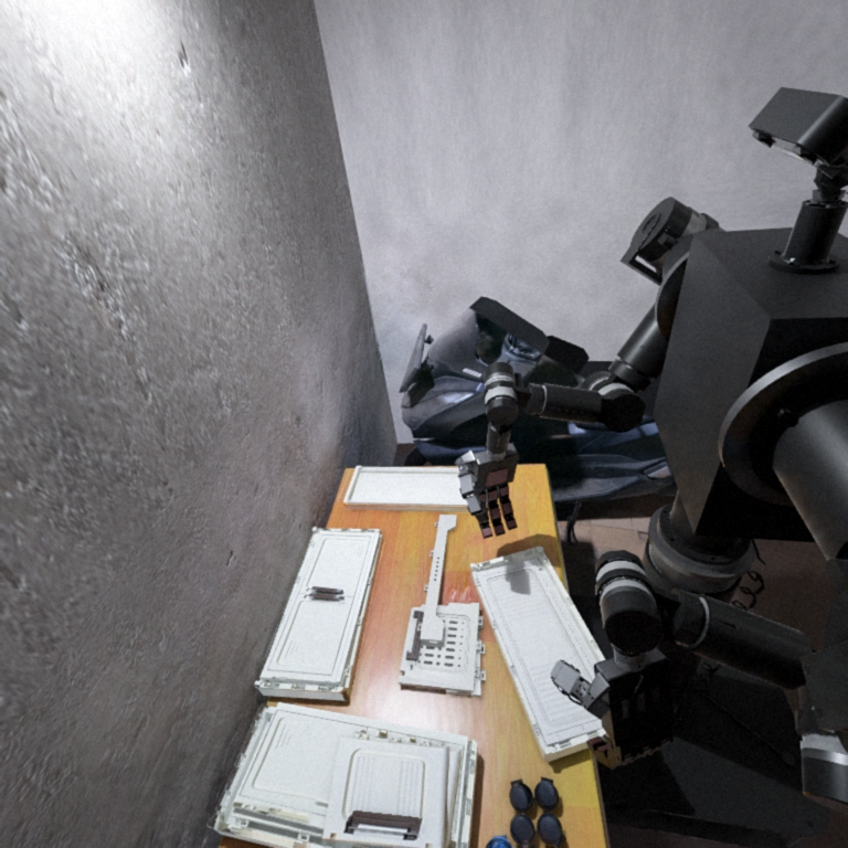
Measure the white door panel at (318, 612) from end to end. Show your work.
Physical size: about 43.7 cm
Opposite edges: (300, 682), (340, 531)
Size in the image = sqrt((340 - 300)^2 + (682 - 531)^2) = 156 px
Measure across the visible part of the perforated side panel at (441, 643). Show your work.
Physical size: about 20.3 cm
Opposite edges: (437, 688), (446, 606)
Size in the image = sqrt((446 - 437)^2 + (688 - 606)^2) = 82 px
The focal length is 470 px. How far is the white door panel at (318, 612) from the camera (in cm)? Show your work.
Distance = focal length * physical size / size in the image = 470 * 43.7 / 156 = 131.7 cm
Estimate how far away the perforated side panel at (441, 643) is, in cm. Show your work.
Distance = focal length * physical size / size in the image = 470 * 20.3 / 82 = 116.4 cm
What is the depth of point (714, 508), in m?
0.64
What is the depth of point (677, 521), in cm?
84.6
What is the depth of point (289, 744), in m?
1.00
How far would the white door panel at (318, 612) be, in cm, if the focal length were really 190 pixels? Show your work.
Distance = focal length * physical size / size in the image = 190 * 43.7 / 156 = 53.2 cm
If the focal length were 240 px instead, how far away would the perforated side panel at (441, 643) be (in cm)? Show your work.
Distance = focal length * physical size / size in the image = 240 * 20.3 / 82 = 59.4 cm
